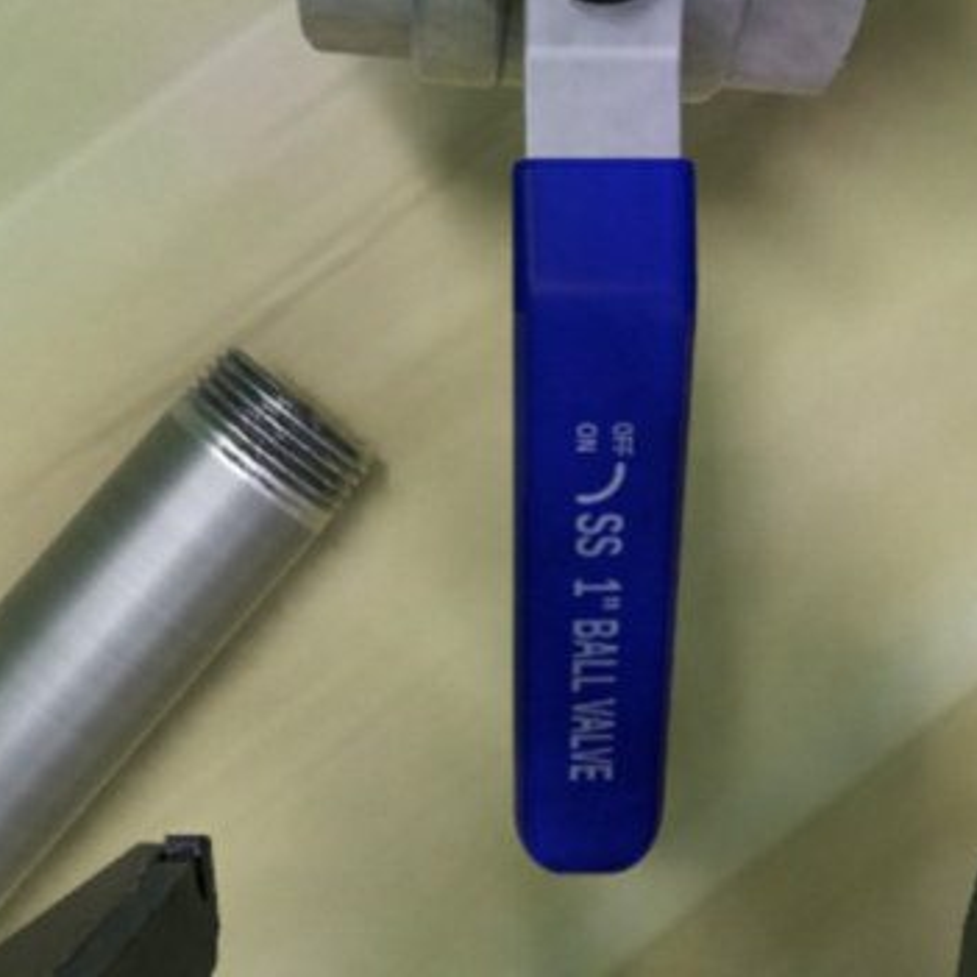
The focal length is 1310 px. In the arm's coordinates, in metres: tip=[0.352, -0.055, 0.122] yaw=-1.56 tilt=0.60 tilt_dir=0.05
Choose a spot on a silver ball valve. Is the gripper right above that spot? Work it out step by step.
Silver ball valve: at (791, 4)
Spot straight below the gripper: (588, 816)
Error right in the image ≈ 0.022 m
Error up in the image ≈ 0.089 m
Image right, in the arm's axes = (cos(yaw), sin(yaw)) = (cos(-1.56), sin(-1.56)) = (0.011, -1.000)
Image up, in the arm's axes = (-sin(yaw), cos(yaw)) = (1.000, 0.011)
Move = error right * image right + error up * image up = 0.022 * (0.011, -1.000) + 0.089 * (1.000, 0.011) = (0.089, -0.021) m
Goal = tip + move = (0.352, -0.055) + (0.089, -0.021) = (0.441, -0.076) m
Length of the move = sqrt(0.089^2 + (-0.021)^2) = 0.091 m
Lined up (within 0.02 m)? 0.091 >= 0.02, so no
